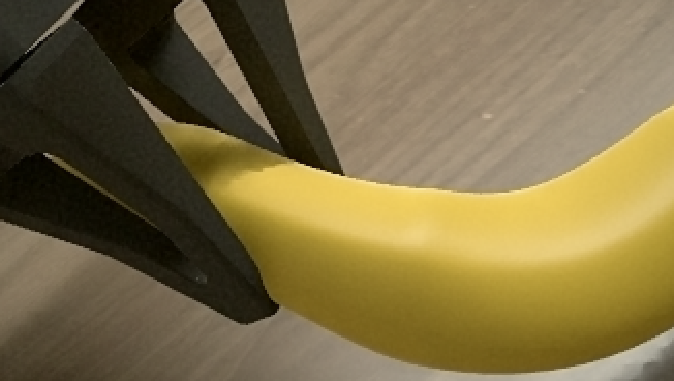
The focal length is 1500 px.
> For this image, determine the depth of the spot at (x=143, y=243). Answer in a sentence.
In camera coordinates, the spot at (x=143, y=243) has a depth of 31.6 cm.
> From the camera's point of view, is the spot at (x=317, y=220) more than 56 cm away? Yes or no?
No
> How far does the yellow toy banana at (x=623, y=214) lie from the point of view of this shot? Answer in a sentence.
The estimated depth of the yellow toy banana at (x=623, y=214) from the camera is 30.1 cm.
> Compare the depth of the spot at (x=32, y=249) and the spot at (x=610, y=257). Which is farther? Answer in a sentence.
Of the spot at (x=32, y=249) and the spot at (x=610, y=257), the camera is farther from the spot at (x=32, y=249).
